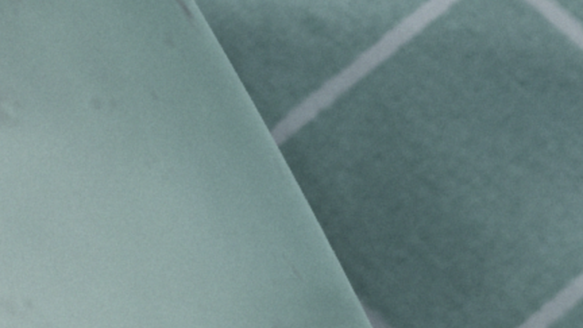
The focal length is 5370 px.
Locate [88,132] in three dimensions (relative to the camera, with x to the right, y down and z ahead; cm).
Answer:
(-2.1, -0.3, 56.8)

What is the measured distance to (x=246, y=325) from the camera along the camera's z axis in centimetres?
56.5

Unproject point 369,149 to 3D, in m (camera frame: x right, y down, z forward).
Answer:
(0.009, -0.002, 0.647)

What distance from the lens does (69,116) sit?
568 mm

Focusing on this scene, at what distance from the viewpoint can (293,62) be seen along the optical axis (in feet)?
2.14

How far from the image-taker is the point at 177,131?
0.57 metres

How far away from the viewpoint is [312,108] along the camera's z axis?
0.65 m

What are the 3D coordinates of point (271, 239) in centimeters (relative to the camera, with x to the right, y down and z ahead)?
(-0.2, 0.8, 57.4)

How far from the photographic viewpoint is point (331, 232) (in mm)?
641

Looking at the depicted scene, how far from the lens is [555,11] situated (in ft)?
2.16

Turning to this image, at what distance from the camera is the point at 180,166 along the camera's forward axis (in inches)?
22.48

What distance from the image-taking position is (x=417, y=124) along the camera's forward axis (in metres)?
0.65
